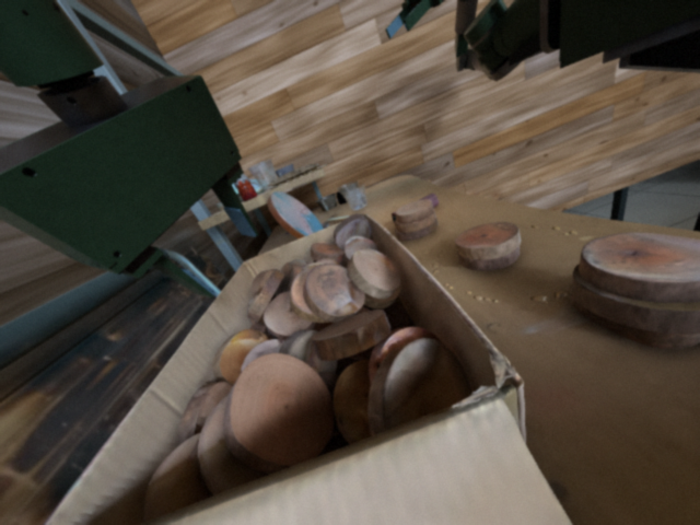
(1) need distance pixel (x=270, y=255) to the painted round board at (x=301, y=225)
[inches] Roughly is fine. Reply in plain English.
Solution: Measured in 3D, the distance from pixel (x=270, y=255) to the painted round board at (x=301, y=225) is 6 in.
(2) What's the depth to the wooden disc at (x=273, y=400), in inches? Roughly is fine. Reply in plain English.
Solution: Relative to the camera, the wooden disc at (x=273, y=400) sits at a depth of 7 in.
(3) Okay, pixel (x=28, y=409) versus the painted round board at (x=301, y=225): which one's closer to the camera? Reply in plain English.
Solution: Weighing pixel (x=28, y=409) against the painted round board at (x=301, y=225) for camera distance, the nearer is pixel (x=28, y=409).
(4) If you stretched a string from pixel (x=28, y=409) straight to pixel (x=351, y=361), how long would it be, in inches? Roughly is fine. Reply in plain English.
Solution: The vector from pixel (x=28, y=409) to pixel (x=351, y=361) has a length of 15 in.
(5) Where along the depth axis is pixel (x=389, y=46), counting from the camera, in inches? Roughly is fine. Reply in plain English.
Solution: From the look of it, pixel (x=389, y=46) is 37 in from the camera.
